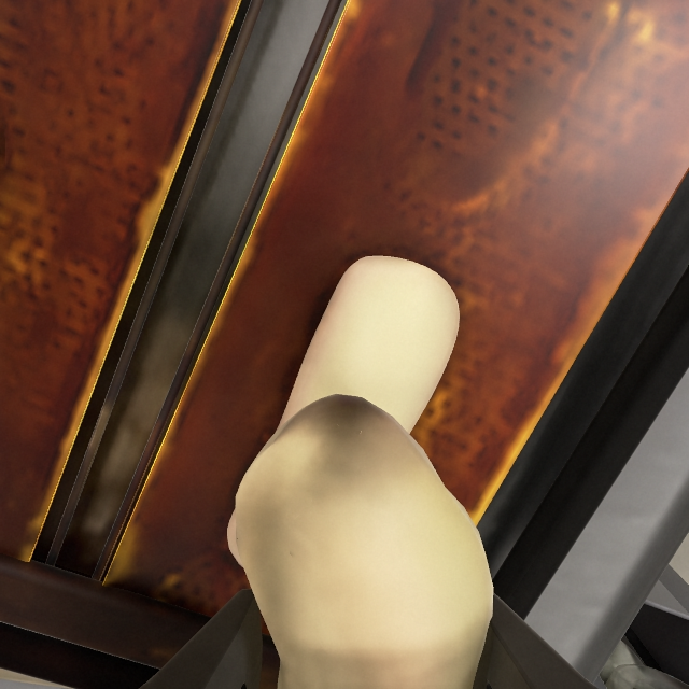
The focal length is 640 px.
more distant: pixel (2,227) or pixel (479,679): pixel (2,227)
pixel (477,575) range from camera: 85 mm
pixel (477,575)–pixel (149,293) distance: 103 mm
pixel (129,661) camera range: 184 mm
